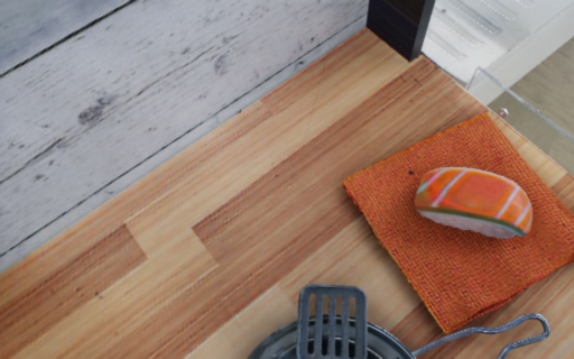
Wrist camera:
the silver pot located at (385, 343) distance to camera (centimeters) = 23
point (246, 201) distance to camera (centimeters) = 29
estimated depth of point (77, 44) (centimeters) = 21
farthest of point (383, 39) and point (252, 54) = point (383, 39)
